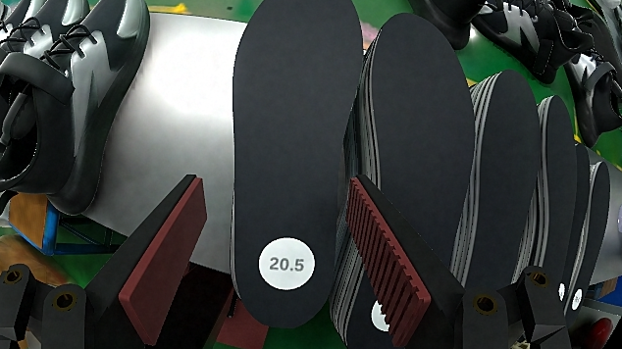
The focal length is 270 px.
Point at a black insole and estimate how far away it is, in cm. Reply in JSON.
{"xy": [280, 260], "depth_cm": 12.9}
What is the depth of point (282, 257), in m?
0.130
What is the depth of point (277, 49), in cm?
15.2
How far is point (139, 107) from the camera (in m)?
0.238
